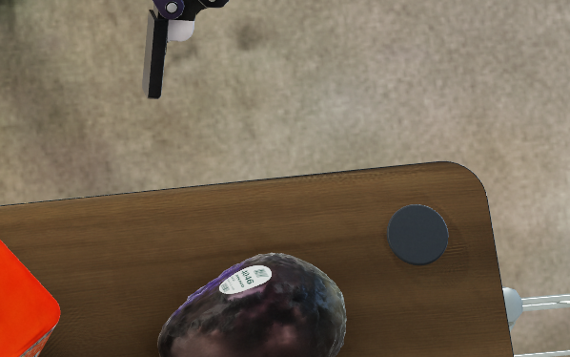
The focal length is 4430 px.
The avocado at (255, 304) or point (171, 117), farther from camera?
Point (171, 117)
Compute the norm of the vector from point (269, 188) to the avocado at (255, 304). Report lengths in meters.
0.10 metres
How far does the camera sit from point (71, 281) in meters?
1.99 metres
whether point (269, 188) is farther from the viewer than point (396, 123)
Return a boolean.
False
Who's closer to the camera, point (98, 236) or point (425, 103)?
Point (98, 236)
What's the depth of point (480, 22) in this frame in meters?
3.56 metres
